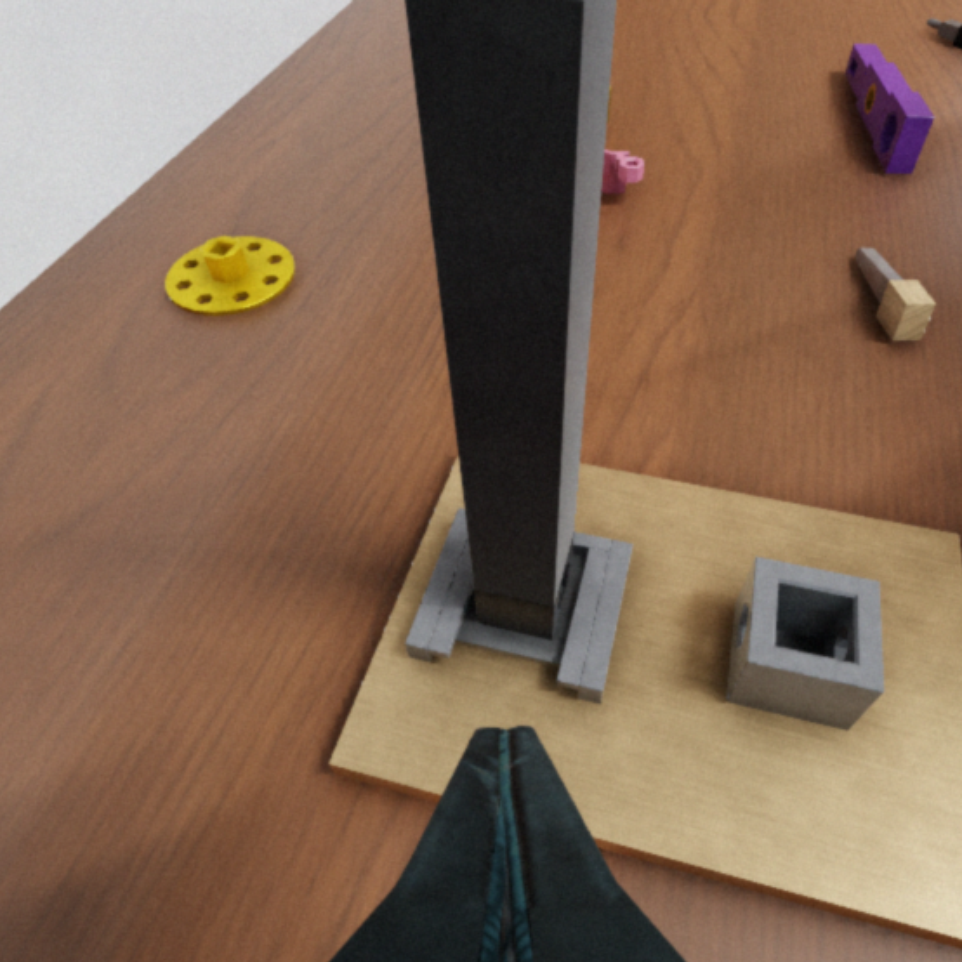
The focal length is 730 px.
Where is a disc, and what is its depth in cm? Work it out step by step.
Position in the image: (237, 266)
Edge pixels: (167, 276), (293, 276)
Apparent size = 293 - 167 = 126 px
True size ≈ 6.9 cm
Distance = focal length * true size / apparent size = 730 * 6.9 / 126 = 40.0 cm
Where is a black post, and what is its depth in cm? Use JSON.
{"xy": [485, 120], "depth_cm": 11.4}
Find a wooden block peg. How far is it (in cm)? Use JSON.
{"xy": [902, 301], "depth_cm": 34.6}
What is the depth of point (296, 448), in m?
0.32
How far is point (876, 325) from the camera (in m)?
0.37
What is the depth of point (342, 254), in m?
0.41
